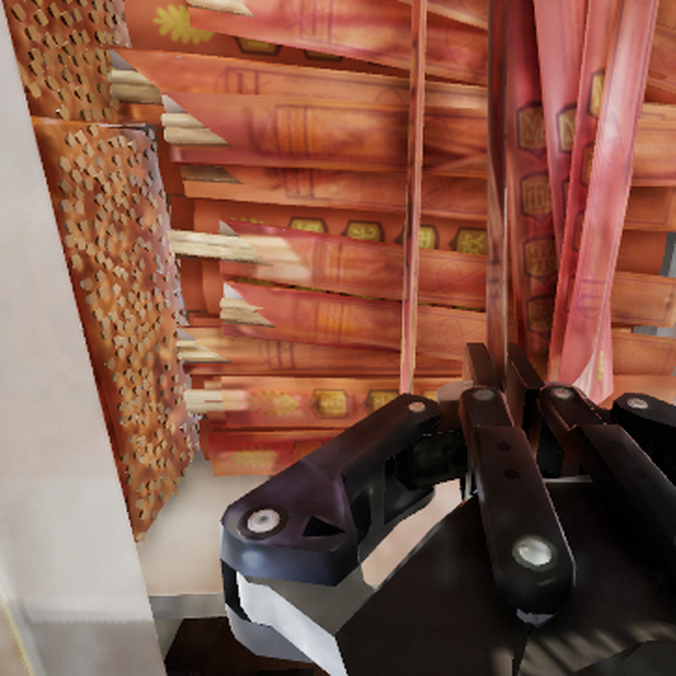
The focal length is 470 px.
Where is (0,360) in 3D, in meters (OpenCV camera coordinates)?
(-0.061, 0.004, 0.102)

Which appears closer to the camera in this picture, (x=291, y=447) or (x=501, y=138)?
(x=501, y=138)

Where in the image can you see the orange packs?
(414, 261)

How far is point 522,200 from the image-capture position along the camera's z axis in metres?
0.18

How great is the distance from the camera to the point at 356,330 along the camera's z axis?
216 mm

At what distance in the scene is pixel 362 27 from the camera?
179mm

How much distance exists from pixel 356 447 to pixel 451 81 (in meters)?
0.16

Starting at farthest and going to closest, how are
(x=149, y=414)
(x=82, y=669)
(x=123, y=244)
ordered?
(x=149, y=414), (x=123, y=244), (x=82, y=669)

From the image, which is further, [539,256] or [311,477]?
[539,256]

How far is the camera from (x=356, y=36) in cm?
18.1

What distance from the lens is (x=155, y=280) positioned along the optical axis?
0.736 ft

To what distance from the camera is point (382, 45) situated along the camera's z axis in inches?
7.12

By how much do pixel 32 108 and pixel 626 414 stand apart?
0.19 m

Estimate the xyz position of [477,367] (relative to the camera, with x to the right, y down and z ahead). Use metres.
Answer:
(0.045, 0.009, 0.141)

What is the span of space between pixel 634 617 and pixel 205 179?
0.679 ft

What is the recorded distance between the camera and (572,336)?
6.94 inches

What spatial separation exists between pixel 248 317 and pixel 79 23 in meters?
0.12

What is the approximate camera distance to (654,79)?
0.557 feet
